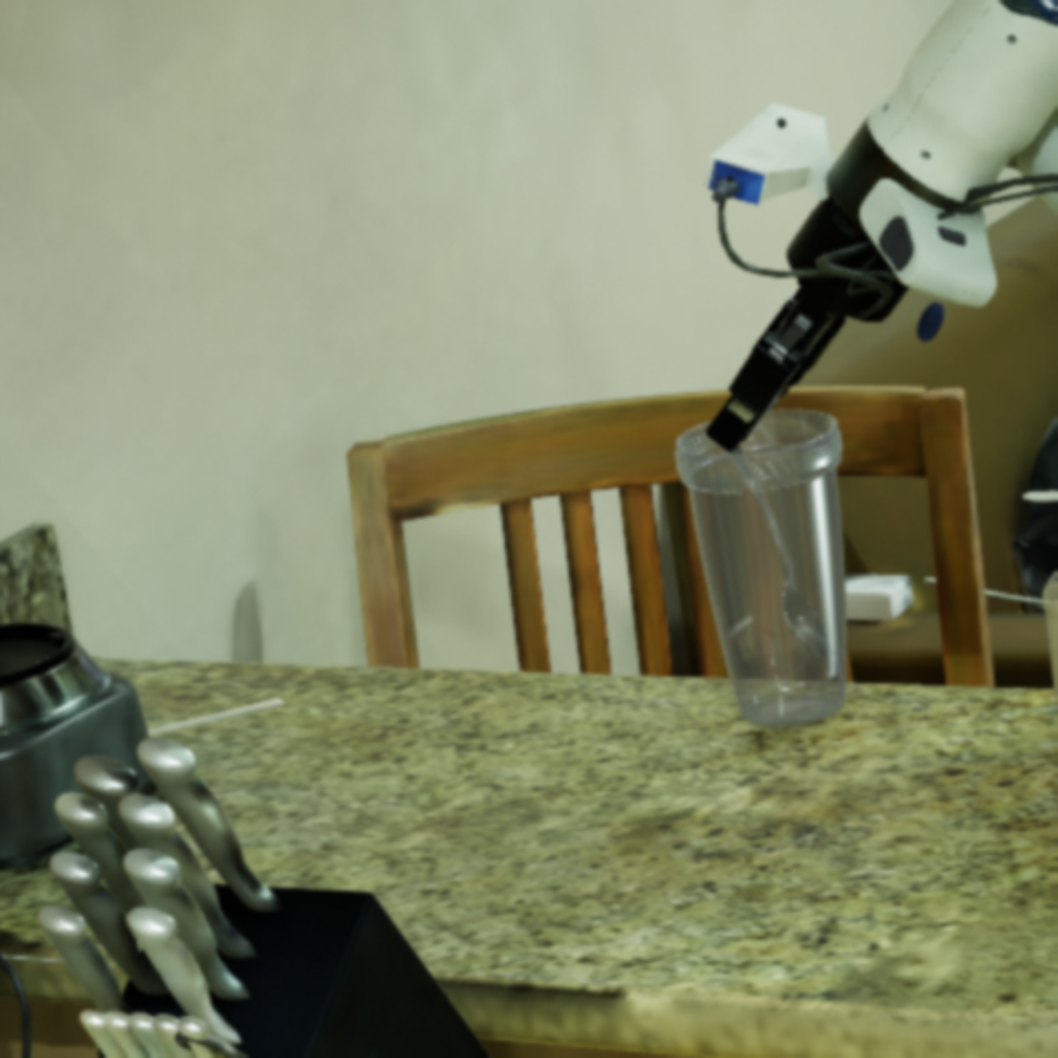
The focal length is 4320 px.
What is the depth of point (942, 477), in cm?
316.5
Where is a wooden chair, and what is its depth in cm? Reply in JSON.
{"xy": [532, 446], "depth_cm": 327.0}
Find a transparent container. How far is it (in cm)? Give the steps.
Pixel: (785, 620)
Opposite edges: (703, 571), (843, 566)
Span in pixels = √((843 − 703)² + (571 − 566)²) = 140 px
Physical span ≈ 8.7 cm
Depth = focal length × physical span / span in pixels = 4320 × 8.7 / 140 = 268.5 cm
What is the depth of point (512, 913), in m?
2.481
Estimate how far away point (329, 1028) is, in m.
2.219
